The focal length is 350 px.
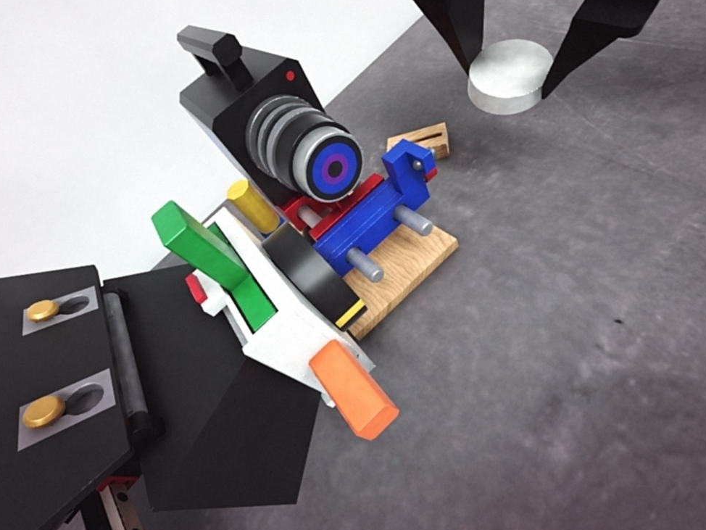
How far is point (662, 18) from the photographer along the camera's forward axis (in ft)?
1.31

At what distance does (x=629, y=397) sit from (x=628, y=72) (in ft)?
1.14

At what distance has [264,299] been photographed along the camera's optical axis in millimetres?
132

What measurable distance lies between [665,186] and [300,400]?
0.34 m

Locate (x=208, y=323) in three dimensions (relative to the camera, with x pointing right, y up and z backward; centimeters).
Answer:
(-6.1, -2.5, -14.7)

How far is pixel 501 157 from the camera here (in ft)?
1.25

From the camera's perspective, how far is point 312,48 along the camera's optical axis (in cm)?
57.9

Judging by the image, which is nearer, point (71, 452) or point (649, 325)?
point (71, 452)

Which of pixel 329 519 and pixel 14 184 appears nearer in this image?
pixel 329 519

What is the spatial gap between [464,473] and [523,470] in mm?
38

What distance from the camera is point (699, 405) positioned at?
0.697 ft

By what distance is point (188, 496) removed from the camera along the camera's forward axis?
0.12 metres

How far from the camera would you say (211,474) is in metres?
0.12

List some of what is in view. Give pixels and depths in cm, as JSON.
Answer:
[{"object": "bracket", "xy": [417, 166], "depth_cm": 22.8}, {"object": "cap", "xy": [500, 83], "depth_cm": 24.0}, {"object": "housing", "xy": [325, 358], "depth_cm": 14.4}, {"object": "rod", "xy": [351, 257], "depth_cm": 25.2}, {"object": "ring", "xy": [330, 297], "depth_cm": 15.3}, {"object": "pin", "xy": [245, 193], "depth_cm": 18.5}]

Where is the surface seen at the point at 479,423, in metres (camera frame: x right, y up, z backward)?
(0.091, -0.113, -0.253)

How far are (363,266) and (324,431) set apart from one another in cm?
15.1

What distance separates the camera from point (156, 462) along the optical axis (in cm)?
11.3

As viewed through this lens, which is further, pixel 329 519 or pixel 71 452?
pixel 329 519
